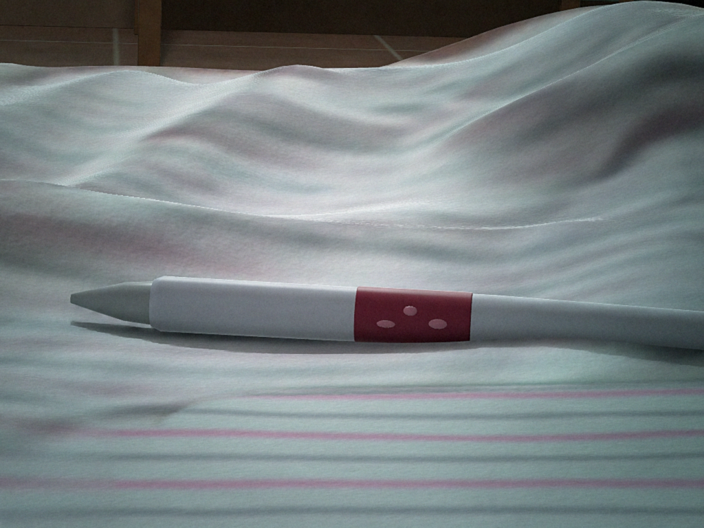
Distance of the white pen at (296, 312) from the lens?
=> 46.6 centimetres.
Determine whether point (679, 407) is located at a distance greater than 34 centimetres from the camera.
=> Yes.
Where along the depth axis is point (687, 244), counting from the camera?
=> 51.8 centimetres.
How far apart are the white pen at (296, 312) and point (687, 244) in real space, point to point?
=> 10.3 centimetres.
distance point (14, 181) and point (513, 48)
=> 24.0 centimetres.
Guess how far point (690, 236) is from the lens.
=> 52.4 centimetres.
